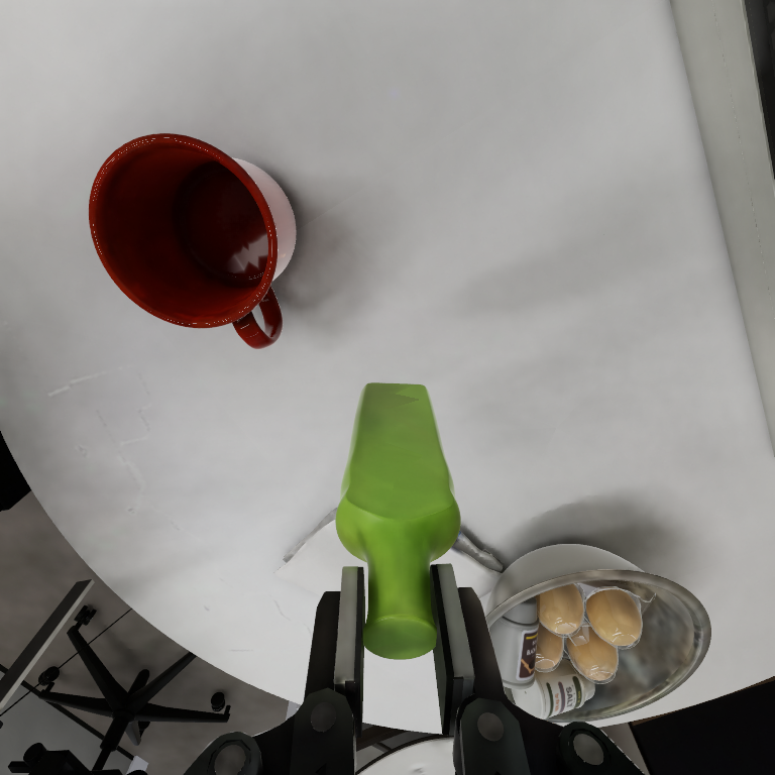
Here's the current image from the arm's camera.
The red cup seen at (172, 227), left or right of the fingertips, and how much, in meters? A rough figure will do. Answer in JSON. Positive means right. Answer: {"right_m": -0.14}
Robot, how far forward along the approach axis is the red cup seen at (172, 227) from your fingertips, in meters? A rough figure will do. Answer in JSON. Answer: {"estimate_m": 0.19}
